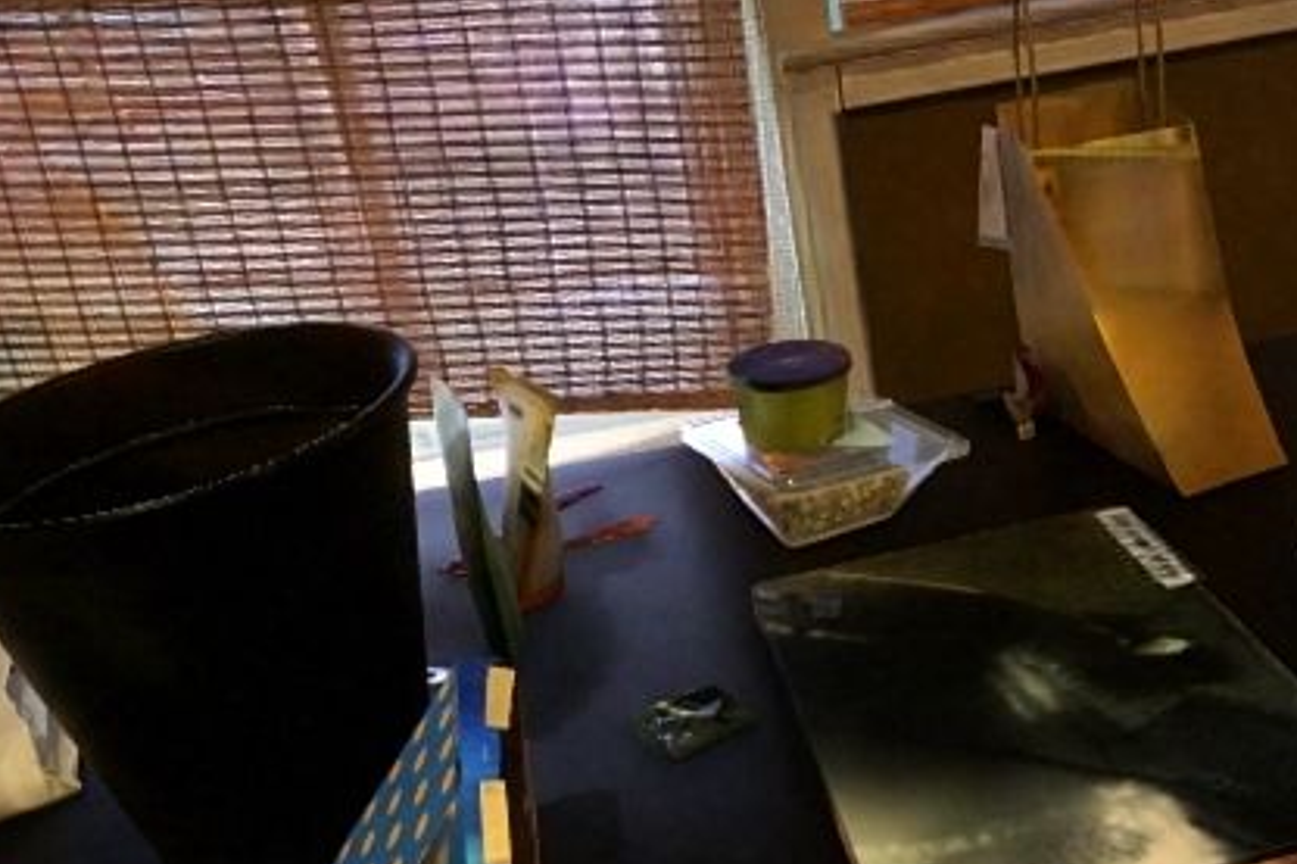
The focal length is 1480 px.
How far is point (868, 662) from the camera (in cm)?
93.5
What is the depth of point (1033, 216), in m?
1.15
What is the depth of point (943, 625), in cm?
96.2
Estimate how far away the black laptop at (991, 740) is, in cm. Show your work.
Physical size ~ 28.2 cm
Edges: (821, 786), (1281, 662)
Apparent size = sqrt((1281 - 821)**2 + (786 - 662)**2) = 476 px
Depth = focal length * physical size / apparent size = 1480 * 28.2 / 476 = 87.7 cm
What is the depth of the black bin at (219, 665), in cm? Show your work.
Physical size ~ 23.8 cm
Edges: (53, 716), (411, 433)
Apparent size = sqrt((411 - 53)**2 + (716 - 433)**2) = 456 px
Depth = focal length * physical size / apparent size = 1480 * 23.8 / 456 = 77.2 cm
